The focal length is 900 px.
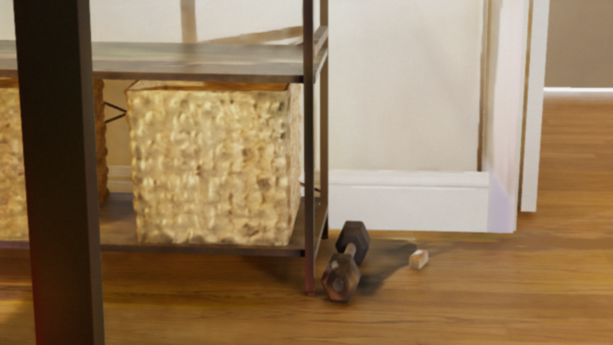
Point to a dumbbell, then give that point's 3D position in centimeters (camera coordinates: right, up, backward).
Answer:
(338,282), at (6.0, -20.4, -166.9)

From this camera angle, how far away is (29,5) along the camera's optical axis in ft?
3.495

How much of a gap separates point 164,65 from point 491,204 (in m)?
0.795

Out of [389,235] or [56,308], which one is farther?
[389,235]

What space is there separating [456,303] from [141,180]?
0.639m

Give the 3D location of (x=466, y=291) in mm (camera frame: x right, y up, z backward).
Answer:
(309, -229, -1739)

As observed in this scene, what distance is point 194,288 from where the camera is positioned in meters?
1.763

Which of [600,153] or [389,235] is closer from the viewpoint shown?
[389,235]

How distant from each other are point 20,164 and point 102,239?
21.3cm

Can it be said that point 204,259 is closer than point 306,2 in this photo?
No

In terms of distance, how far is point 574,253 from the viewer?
1.925 meters

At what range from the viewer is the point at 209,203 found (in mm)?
1713

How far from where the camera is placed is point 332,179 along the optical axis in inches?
79.23

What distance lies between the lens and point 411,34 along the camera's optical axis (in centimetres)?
193.1

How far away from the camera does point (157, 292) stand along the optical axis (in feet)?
5.727

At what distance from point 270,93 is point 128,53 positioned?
36.1 centimetres

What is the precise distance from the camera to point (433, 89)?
1961 millimetres

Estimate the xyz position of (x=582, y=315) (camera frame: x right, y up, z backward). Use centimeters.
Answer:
(49.9, -25.9, -162.8)
